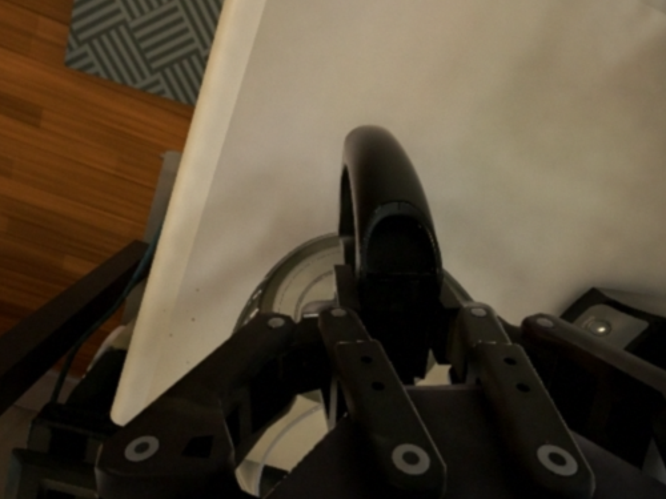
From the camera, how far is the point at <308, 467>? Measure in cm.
7.5 centimeters
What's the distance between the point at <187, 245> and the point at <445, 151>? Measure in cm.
19.0 centimeters
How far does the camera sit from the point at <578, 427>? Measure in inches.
4.4 inches
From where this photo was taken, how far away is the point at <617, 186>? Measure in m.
0.280 meters
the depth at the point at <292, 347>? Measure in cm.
11.4 centimeters
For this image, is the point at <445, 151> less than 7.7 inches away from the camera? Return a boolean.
False
